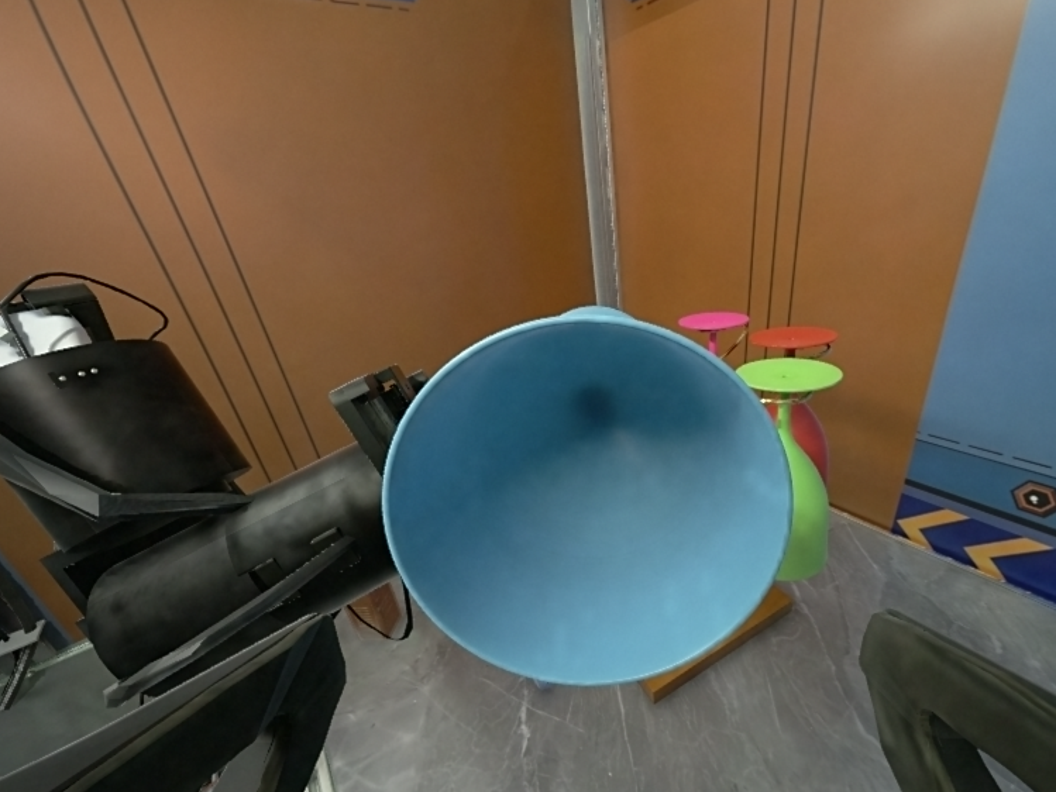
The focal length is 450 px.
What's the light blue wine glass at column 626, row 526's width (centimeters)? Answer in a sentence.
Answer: Side to side, the width of the light blue wine glass at column 626, row 526 is about 8 centimeters.
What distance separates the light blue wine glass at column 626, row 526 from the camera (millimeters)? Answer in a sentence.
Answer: The light blue wine glass at column 626, row 526 is at a depth of 156 millimeters.
